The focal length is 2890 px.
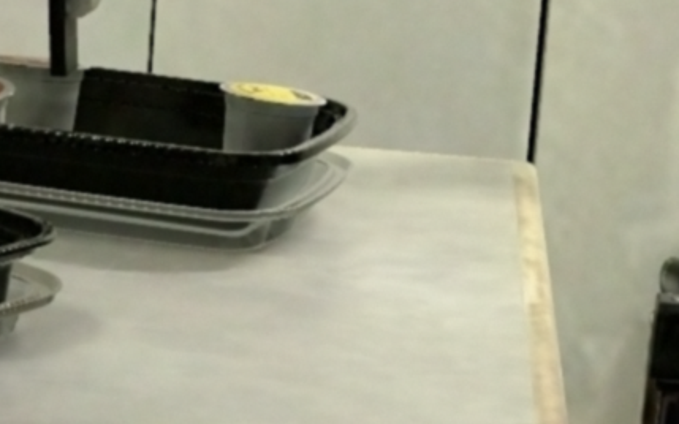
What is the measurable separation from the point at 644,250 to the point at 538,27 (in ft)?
0.805

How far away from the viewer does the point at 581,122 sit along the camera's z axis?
2.818 metres

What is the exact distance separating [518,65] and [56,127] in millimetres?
1473

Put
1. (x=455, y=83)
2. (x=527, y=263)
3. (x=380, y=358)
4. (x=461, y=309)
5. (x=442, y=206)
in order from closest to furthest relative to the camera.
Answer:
(x=380, y=358)
(x=461, y=309)
(x=527, y=263)
(x=442, y=206)
(x=455, y=83)

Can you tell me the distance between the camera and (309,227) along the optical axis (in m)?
1.332

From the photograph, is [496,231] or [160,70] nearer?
[496,231]

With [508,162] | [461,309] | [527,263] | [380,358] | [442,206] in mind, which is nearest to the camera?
[380,358]

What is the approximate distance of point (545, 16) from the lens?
2857 millimetres

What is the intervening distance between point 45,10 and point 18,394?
1797 millimetres

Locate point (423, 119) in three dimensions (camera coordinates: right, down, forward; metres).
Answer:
(0.082, -0.090, 2.824)

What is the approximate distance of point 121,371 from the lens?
1086 millimetres

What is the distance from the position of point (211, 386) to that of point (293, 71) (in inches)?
69.14

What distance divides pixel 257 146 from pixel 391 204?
0.283 feet

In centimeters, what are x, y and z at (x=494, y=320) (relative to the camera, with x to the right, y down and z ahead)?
(6.4, 4.5, 119.7)

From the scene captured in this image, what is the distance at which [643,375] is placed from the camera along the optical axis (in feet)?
9.355

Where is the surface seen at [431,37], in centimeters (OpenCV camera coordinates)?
(8.9, -17.0, 280.5)

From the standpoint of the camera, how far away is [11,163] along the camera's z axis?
1.286 metres

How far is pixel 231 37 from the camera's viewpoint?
281.4cm

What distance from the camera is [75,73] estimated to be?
4.499ft

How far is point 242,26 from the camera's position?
9.224 feet

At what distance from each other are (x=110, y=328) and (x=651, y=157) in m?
1.730

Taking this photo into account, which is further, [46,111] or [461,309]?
[46,111]

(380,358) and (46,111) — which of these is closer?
(380,358)
